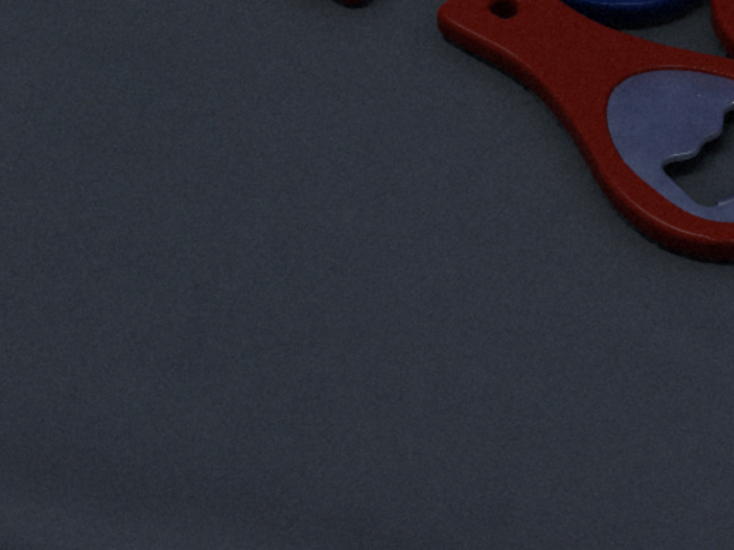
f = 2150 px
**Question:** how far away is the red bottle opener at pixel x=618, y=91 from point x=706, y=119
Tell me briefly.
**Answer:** Looks like 19mm.

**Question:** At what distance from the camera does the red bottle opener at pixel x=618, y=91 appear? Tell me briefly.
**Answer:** Roughly 439mm.

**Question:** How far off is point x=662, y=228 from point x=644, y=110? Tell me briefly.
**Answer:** Straight line: 31mm.

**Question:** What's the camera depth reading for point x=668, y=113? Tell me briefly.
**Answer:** It's 435mm away.

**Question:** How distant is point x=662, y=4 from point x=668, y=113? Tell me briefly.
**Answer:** Just about 32mm.

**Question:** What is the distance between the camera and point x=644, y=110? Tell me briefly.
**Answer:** Depth: 436mm.

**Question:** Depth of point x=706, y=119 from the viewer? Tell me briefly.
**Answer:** It's roughly 434mm from the lens.

